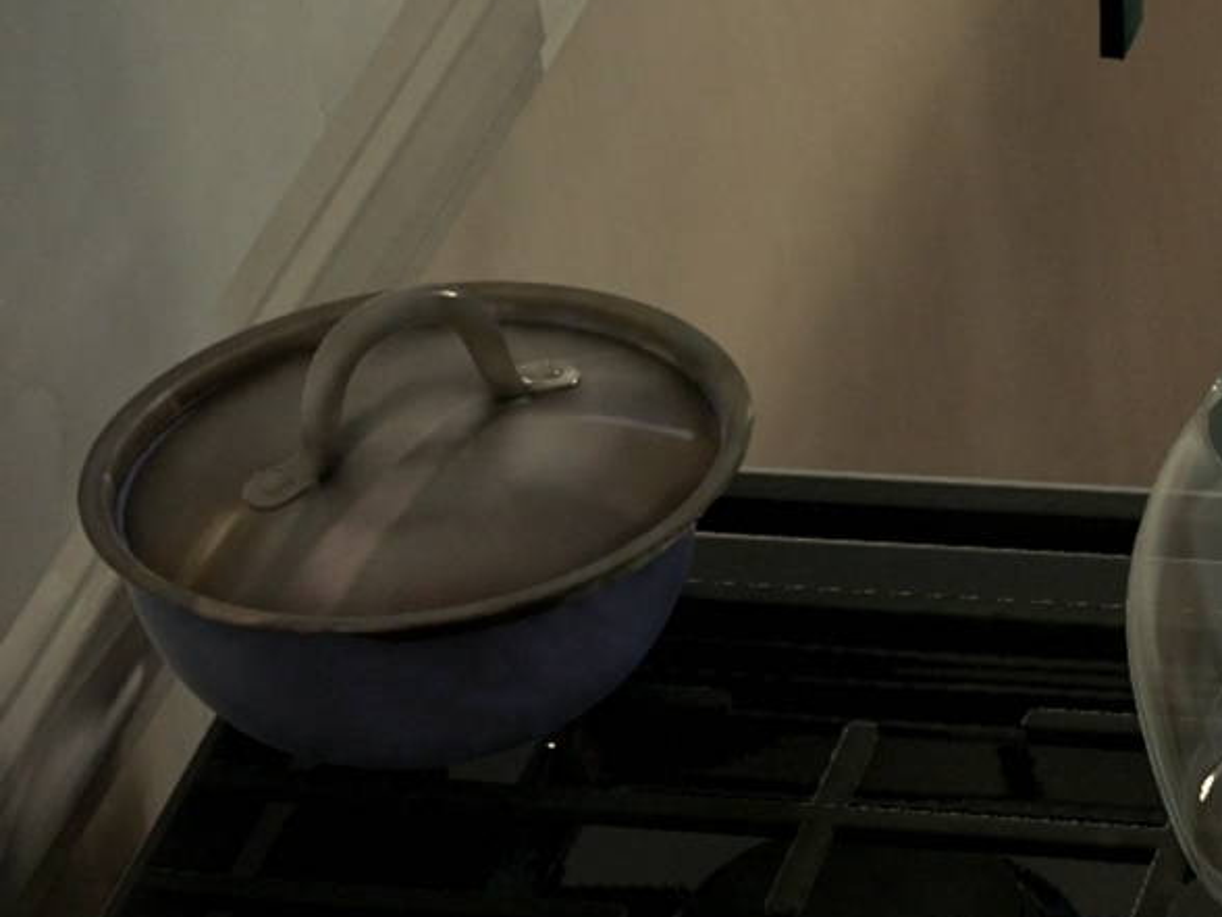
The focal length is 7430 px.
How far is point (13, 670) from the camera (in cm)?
223.0
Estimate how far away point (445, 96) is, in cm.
252.1
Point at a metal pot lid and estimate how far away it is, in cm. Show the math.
Position in the image: (402, 470)
Endpoints: (83, 527), (751, 399)
Apparent size = √((751 − 83)² + (527 − 399)²) = 680 px
Real size ≈ 19.5 cm
Distance = focal length × real size ÷ apparent size = 7430 × 19.5 ÷ 680 = 213.1 cm
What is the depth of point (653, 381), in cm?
217.0
